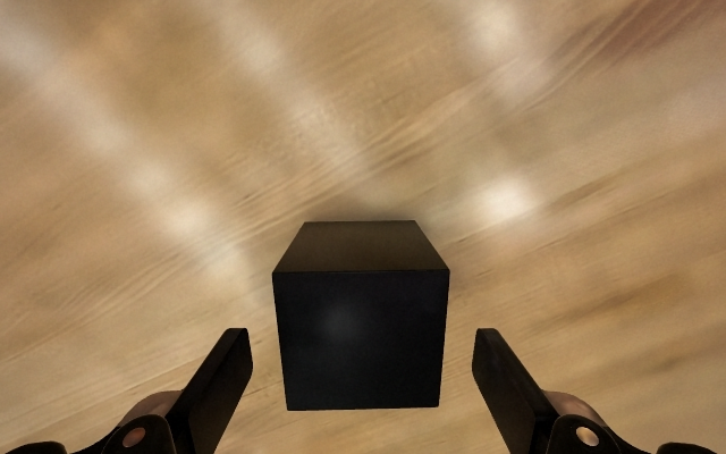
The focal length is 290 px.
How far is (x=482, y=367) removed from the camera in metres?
0.103

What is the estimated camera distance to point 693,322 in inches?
7.63

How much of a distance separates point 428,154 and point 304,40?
0.085m

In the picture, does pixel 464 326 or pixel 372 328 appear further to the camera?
pixel 464 326

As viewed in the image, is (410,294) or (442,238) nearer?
(410,294)

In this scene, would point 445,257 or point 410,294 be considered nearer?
point 410,294

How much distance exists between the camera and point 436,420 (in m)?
0.217

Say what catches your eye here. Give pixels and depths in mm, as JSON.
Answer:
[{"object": "black block", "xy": [352, 329], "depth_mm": 113}]

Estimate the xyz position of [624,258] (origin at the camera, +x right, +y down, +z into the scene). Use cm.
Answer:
(16.2, 1.9, 18.0)

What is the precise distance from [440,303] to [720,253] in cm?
20.5

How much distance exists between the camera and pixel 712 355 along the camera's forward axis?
20.2cm

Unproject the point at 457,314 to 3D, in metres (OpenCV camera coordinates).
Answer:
(0.062, 0.058, 0.190)

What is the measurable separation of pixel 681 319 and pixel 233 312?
29.6 cm

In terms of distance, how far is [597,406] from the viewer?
21.4cm

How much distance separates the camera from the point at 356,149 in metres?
0.159

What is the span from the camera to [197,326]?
0.191 meters

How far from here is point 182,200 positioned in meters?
0.166

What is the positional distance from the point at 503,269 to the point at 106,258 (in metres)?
0.244
